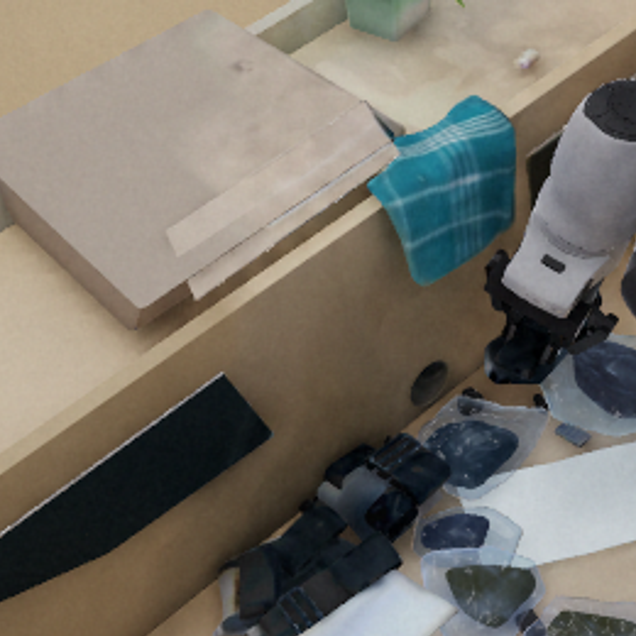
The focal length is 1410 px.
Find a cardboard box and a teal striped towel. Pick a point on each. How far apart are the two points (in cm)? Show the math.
Cardboard box: pixel (101, 147), depth ~ 124.4 cm
Teal striped towel: pixel (446, 179), depth ~ 123.3 cm
Gap in the image plane ~ 30.7 cm
Depth gap = 124.4 - 123.3 = 1.1 cm
Straight-line distance = sqrt(gap in the image plane**2 + depth gap**2) = sqrt(30.7**2 + 1.1**2) = 30.7 cm
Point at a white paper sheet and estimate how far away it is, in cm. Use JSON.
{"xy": [566, 514], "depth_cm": 133.9}
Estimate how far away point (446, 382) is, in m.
1.433
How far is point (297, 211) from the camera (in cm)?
118.4
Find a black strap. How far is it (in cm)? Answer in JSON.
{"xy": [392, 495], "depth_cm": 131.0}
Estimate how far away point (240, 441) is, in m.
1.232
